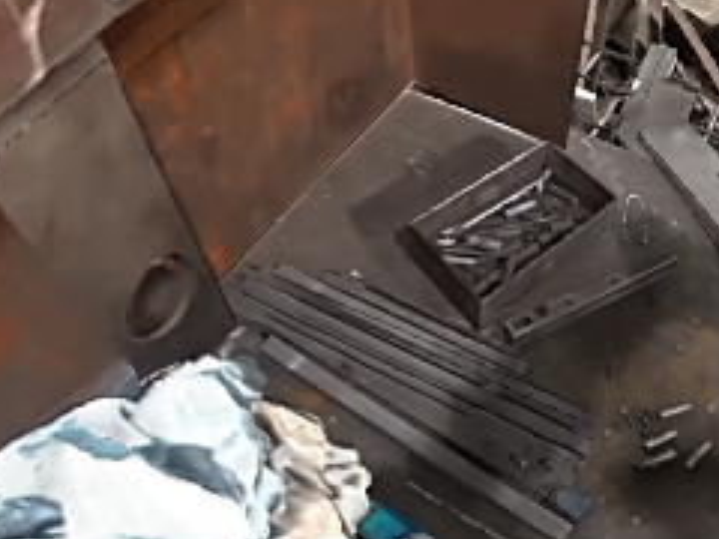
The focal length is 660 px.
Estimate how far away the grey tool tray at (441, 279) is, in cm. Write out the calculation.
True size ~ 10.6 cm
Edges: (478, 182), (550, 273)
Size in the image = sqrt((550 - 478)**2 + (273 - 182)**2) = 116 px
Depth = focal length * true size / size in the image = 660 * 10.6 / 116 = 60.3 cm
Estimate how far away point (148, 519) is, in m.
0.40
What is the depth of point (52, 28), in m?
0.26
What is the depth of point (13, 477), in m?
0.39
